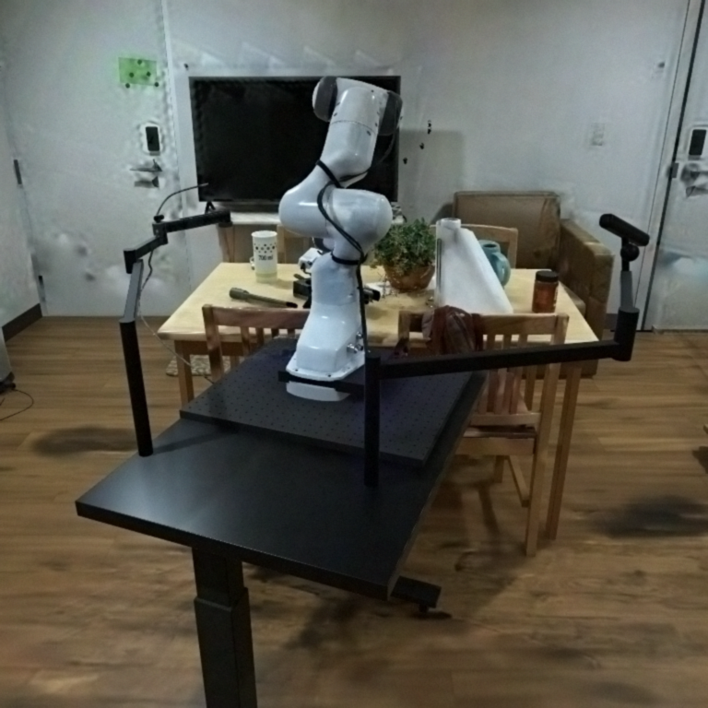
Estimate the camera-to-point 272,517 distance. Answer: roughly 1.14 metres
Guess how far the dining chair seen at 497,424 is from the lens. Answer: roughly 1.99 metres
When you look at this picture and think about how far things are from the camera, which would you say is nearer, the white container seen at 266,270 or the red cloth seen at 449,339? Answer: the red cloth
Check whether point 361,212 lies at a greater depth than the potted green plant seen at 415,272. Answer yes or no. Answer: no
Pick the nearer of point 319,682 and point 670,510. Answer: point 319,682
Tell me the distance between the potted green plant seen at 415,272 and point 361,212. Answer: roughly 0.89 metres
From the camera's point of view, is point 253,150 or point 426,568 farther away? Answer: point 253,150
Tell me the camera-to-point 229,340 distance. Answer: roughly 1.99 metres
